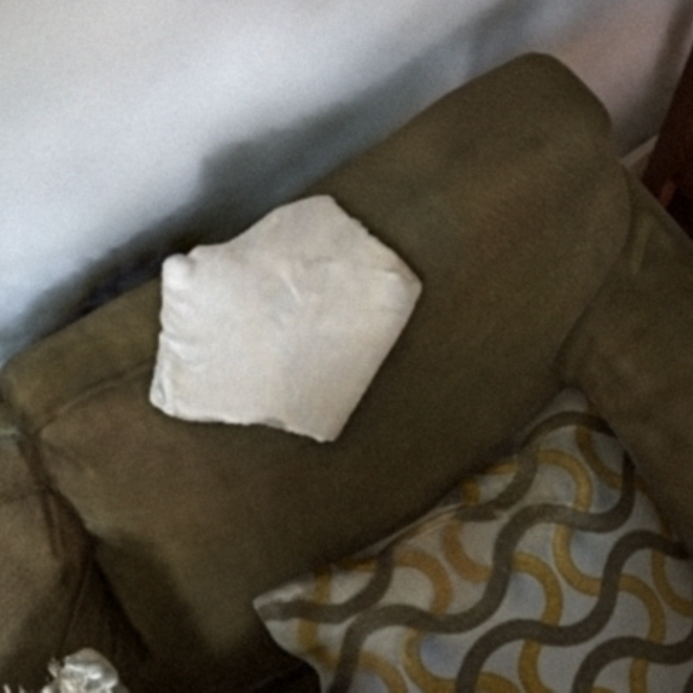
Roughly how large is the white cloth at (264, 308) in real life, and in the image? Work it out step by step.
Real span ≈ 24.0 cm
Edge pixels: (162, 292), (400, 331)
Apparent span = √((400 − 162)² + (331 − 292)²) = 241 px
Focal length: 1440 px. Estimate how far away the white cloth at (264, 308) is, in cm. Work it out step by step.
Distance from the camera = focal length × real span ÷ apparent span = 1440 × 24.0 ÷ 241 = 143.4 cm
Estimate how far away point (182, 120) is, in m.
1.440
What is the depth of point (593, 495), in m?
1.548
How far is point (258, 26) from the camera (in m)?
1.399
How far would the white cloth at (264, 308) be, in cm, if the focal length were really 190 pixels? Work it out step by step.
Distance from the camera = focal length × real span ÷ apparent span = 190 × 24.0 ÷ 241 = 18.9 cm
